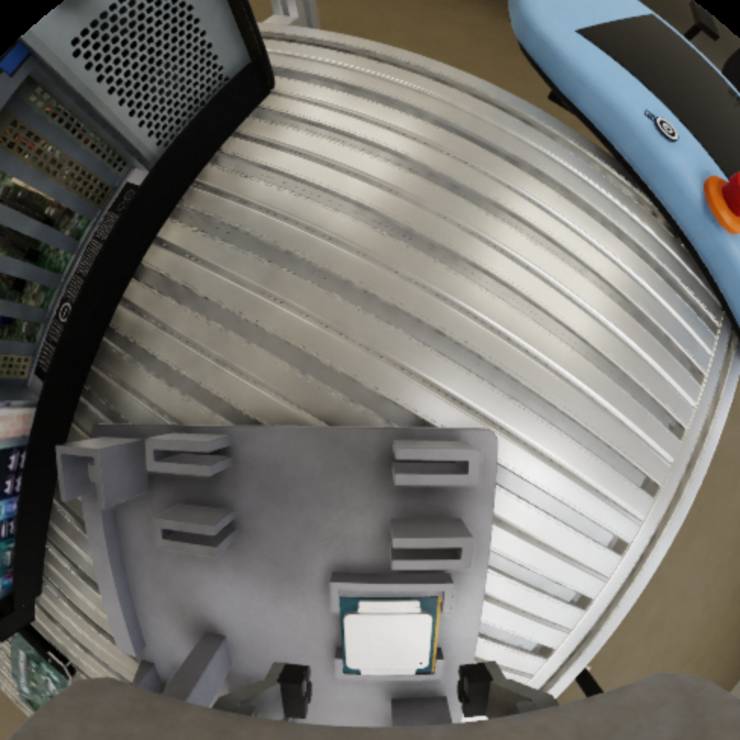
**How much do I need to move up or down, in my own frame, to center the gripper on the spot at pixel <613, 458>?
1) up: 9 cm
2) down: 9 cm**
1)

**Which is closer to the gripper's jaws: the silver cpu, or the spot at pixel <376, 290>?
1) the silver cpu
2) the spot at pixel <376, 290>**
1)

**Q: in the gripper frame, how should the end effector translate to align with the spot at pixel <172, 560>?
1) left: 12 cm, then up: 3 cm
2) right: 12 cm, then up: 3 cm
3) left: 12 cm, then down: 3 cm
4) right: 12 cm, then down: 3 cm**
1)

**Say whether the arm needs to shift left or right to align with the spot at pixel <613, 458>.
1) right
2) left**
1)

**Given the gripper's current pointing direction, how far ahead of the fingertips is the spot at pixel <613, 458>?
1) 15 cm
2) 8 cm
3) 5 cm**
3)

**What's the forward offset of the spot at pixel <172, 560> from the fingertips along the tool axis?
1) 1 cm
2) 2 cm
3) 9 cm
4) 4 cm**
4)

